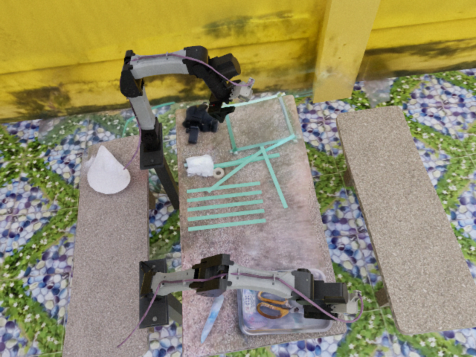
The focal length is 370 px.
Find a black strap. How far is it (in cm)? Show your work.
Location: (202, 117)
Edge pixels: (187, 107), (203, 132)
Size in pixels = √((203 − 187)² + (132 − 107)²) = 30 px
Real size ≈ 13.3 cm
Depth = focal length × real size / size in pixels = 370 × 13.3 / 30 = 164.0 cm
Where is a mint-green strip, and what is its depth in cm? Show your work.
Location: (256, 220)
Edge pixels: (188, 229), (265, 220)
Size in pixels = √((265 − 188)² + (229 − 220)²) = 78 px
Real size ≈ 29.0 cm
Depth = focal length × real size / size in pixels = 370 × 29.0 / 78 = 137.6 cm
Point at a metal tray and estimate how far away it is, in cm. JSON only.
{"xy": [319, 326], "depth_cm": 117.8}
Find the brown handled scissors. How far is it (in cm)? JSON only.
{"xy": [282, 310], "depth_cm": 119.4}
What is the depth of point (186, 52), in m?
1.13
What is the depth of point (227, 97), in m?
1.24
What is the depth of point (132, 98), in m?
1.26
